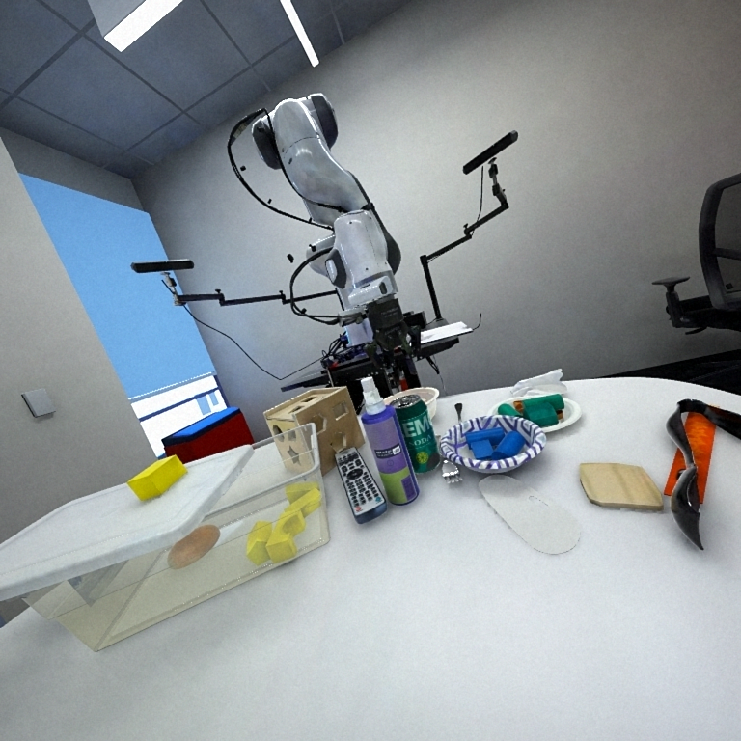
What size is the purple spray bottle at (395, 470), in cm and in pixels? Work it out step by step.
Actual span: about 14.1 cm
Edge pixels: (377, 413), (407, 504)
Apparent span = sqrt((407 - 377)^2 + (504 - 413)^2) = 96 px
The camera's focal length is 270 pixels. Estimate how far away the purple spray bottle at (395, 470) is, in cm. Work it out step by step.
Distance from the camera = focal length * actual span / apparent span = 270 * 14.1 / 96 = 39.7 cm
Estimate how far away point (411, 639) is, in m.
0.229
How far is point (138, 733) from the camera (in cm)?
22.3
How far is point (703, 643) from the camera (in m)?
0.177
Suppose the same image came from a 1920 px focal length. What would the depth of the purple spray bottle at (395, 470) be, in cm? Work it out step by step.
Distance from the camera = focal length * actual span / apparent span = 1920 * 14.1 / 96 = 282.0 cm
